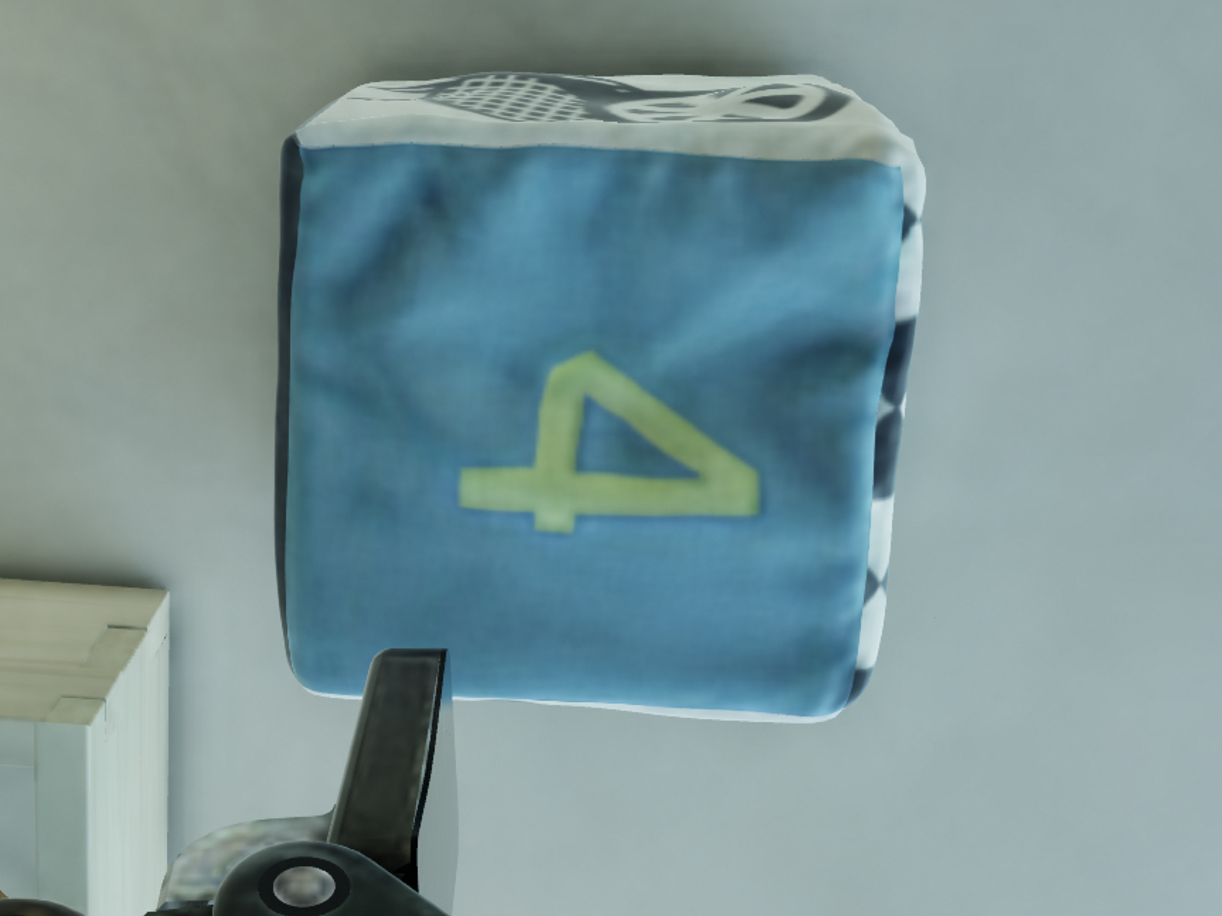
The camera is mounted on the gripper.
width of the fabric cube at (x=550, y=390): 0.080 metres
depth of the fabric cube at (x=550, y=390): 0.214 metres
